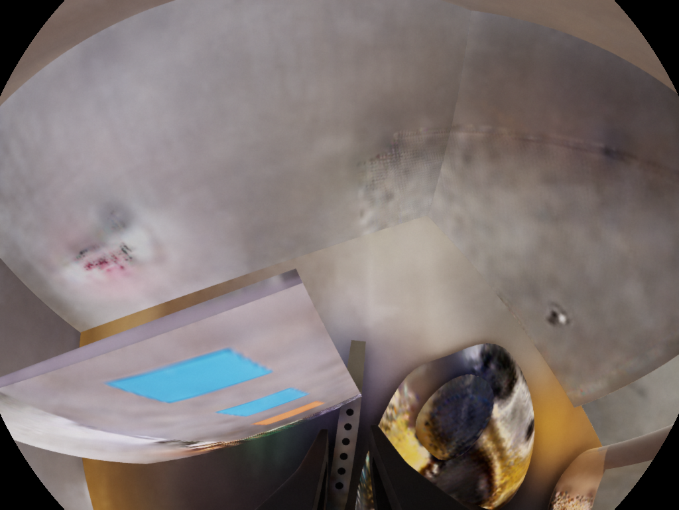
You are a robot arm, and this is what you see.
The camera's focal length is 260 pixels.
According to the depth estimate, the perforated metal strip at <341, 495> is 80mm from the camera.
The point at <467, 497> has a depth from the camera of 71mm.
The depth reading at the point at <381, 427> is 101mm.
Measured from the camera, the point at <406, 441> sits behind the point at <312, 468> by 29mm.
